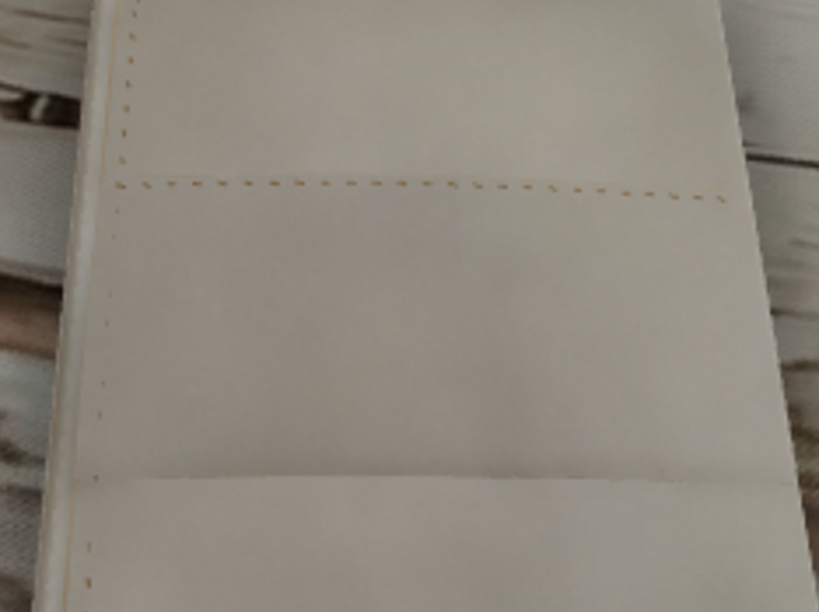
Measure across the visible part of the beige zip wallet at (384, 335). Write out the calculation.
Actual span ≈ 8.7 cm
Opposite edges: (60, 335), (773, 335)
Apparent span = 773 - 60 = 713 px
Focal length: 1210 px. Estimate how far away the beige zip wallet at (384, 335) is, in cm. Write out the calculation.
Depth = focal length · actual span / apparent span = 1210 · 8.7 / 713 = 14.8 cm
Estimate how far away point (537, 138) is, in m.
0.157
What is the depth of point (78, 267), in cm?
14.7
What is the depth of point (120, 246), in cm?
14.9
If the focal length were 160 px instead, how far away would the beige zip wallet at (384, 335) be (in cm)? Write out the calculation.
Depth = focal length · actual span / apparent span = 160 · 8.7 / 713 = 2.0 cm
